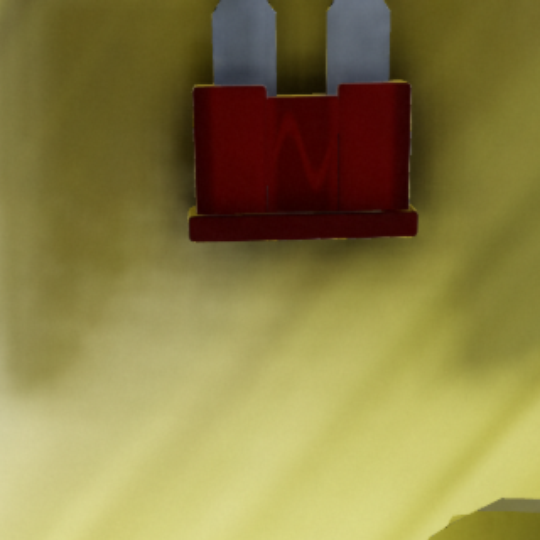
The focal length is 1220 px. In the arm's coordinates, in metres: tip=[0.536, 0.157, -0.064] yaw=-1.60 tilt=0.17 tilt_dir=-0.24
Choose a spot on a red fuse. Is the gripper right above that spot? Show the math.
Red fuse: at (333, 183)
Going straight down, the gripper lands at: (173, 342)
Offset right in the image ≈ 0.015 m
Offset up in the image ≈ 0.015 m
Image right, in the arm's axes = (cos(yaw), sin(yaw)) = (cos(-1.60), sin(-1.60)) = (-0.029, -1.000)
Image up, in the arm's axes = (-sin(yaw), cos(yaw)) = (1.000, -0.029)
Move = offset right * image right + offset up * image up = 0.015 * (-0.029, -1.000) + 0.015 * (1.000, -0.029) = (0.015, -0.015) m
New position = tip + move = (0.536, 0.157) + (0.015, -0.015) = (0.551, 0.142) m
Distance to move = sqrt(0.015^2 + (-0.015)^2) = 0.021 m
Lined up (within 0.02 m)? 0.021 >= 0.02, so no
